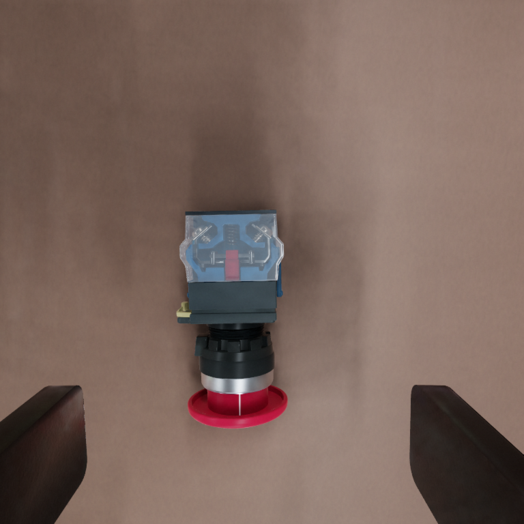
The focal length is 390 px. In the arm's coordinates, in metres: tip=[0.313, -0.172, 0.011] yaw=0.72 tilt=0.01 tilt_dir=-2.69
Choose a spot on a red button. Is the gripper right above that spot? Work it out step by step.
Red button: pixel (243, 358)
Going straight down, the gripper lands at: (257, 346)
Offset right in the image ≈ -0.005 m
Offset up in the image ≈ -0.003 m
Image right, in the arm's axes = (cos(yaw), sin(yaw)) = (cos(0.72), sin(0.72)) = (0.752, 0.659)
Image up, in the arm's axes = (-sin(yaw), cos(yaw)) = (-0.659, 0.752)
Move = offset right × image right + offset up × image up = -0.005 × (0.752, 0.659) + (-0.003) × (-0.659, 0.752) = (-0.002, -0.006) m
Goal = tip + move = (0.313, -0.172) + (-0.002, -0.006) = (0.311, -0.178) m
Distance to move = √((-0.002)² + (-0.006)²) = 0.006 m
Lined up (within 0.02 m)? 0.006 < 0.02, so yes
